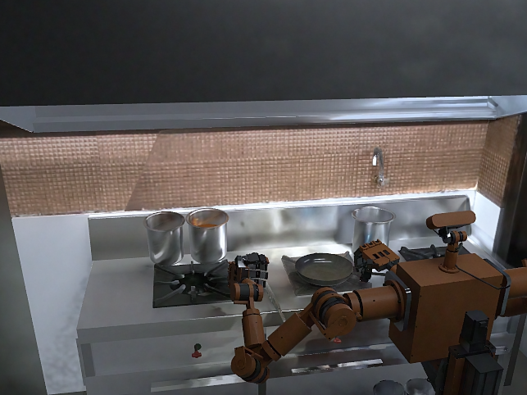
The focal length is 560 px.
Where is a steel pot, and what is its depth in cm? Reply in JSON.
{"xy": [204, 242], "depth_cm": 271.7}
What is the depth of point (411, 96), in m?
1.982
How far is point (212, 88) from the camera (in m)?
1.845
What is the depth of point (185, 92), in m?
1.835
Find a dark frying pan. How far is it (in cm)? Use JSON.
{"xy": [306, 265], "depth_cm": 274.6}
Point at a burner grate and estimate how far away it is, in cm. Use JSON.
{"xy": [163, 273], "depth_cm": 270.9}
